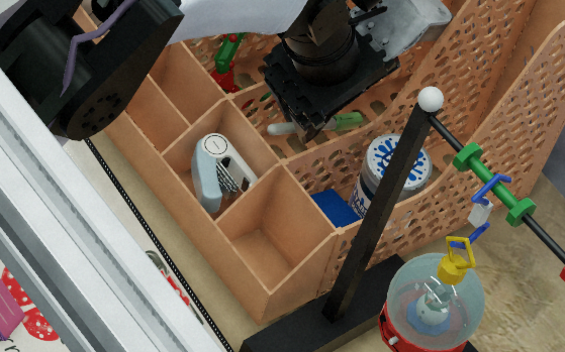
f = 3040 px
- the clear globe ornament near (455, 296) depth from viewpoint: 2.4 m.
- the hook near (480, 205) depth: 2.4 m.
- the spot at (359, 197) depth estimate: 2.6 m.
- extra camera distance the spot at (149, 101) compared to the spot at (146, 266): 1.3 m.
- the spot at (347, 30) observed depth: 2.5 m.
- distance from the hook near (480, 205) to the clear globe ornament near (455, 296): 0.1 m.
